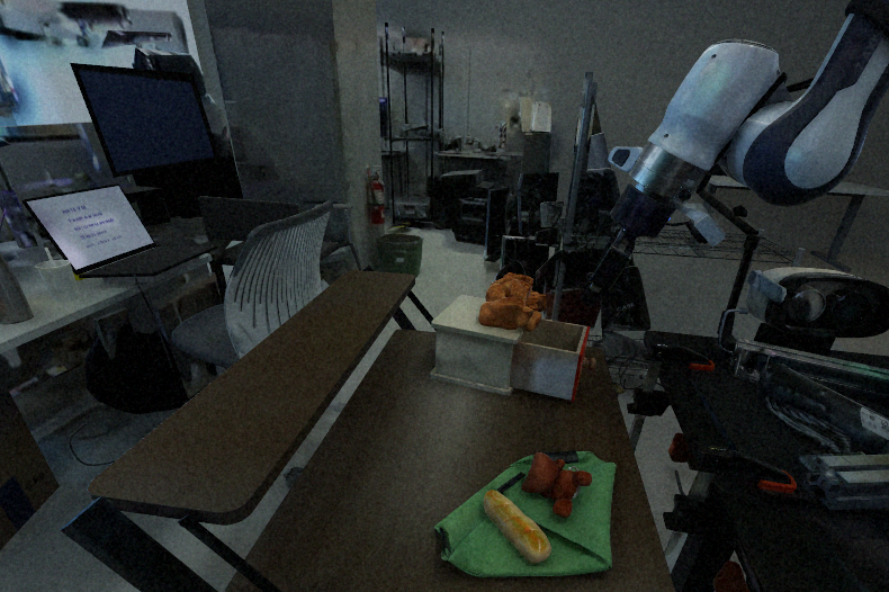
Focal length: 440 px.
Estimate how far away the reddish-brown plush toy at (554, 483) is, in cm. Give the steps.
True size ≈ 6.2 cm
Edge pixels: (529, 471), (577, 495)
Apparent size = √((577 - 529)² + (495 - 471)²) = 54 px
Distance from the camera = focal length · true size / apparent size = 440 · 6.2 / 54 = 50.5 cm
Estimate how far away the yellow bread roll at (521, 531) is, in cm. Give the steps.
True size ≈ 9.7 cm
Edge pixels: (486, 493), (546, 558)
Apparent size = √((546 - 486)² + (558 - 493)²) = 88 px
Distance from the camera = focal length · true size / apparent size = 440 · 9.7 / 88 = 48.5 cm
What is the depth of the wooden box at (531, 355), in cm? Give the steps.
True size ≈ 27.6 cm
Edge pixels: (435, 333), (594, 370)
Apparent size = √((594 - 435)² + (370 - 333)²) = 163 px
Distance from the camera = focal length · true size / apparent size = 440 · 27.6 / 163 = 74.5 cm
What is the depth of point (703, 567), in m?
0.688
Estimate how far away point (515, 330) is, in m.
0.722
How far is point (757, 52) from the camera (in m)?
0.478
